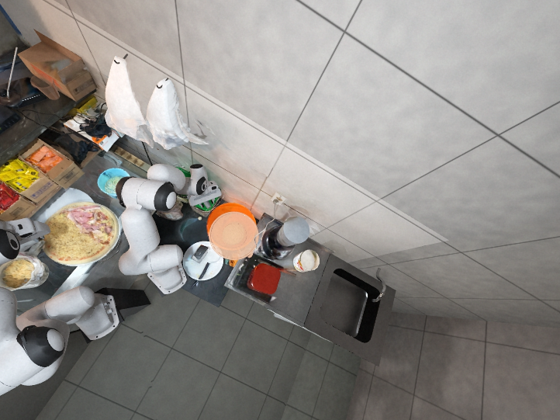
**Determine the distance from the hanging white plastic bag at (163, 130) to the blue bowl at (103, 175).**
approximately 0.61m

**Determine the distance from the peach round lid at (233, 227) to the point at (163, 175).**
approximately 0.70m

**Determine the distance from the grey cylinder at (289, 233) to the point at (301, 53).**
approximately 0.85m

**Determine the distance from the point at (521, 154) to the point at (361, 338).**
approximately 1.52m

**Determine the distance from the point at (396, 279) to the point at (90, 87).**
approximately 2.13m

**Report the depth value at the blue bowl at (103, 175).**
approximately 1.33m

